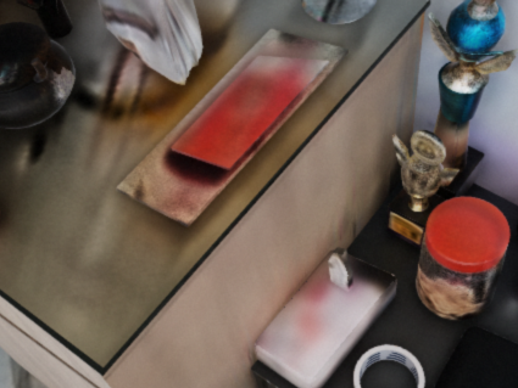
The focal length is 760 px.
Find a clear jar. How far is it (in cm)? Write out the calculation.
Pixel: (471, 281)
Edge pixels: (421, 248), (501, 268)
Size in the image = √((501 − 421)² + (268 − 248)²) = 82 px
Physical size ≈ 10.2 cm
Distance from the camera = focal length × physical size / size in the image = 760 × 10.2 / 82 = 94.5 cm
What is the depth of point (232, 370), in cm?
101.6
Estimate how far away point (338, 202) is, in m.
1.017
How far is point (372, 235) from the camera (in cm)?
115.2
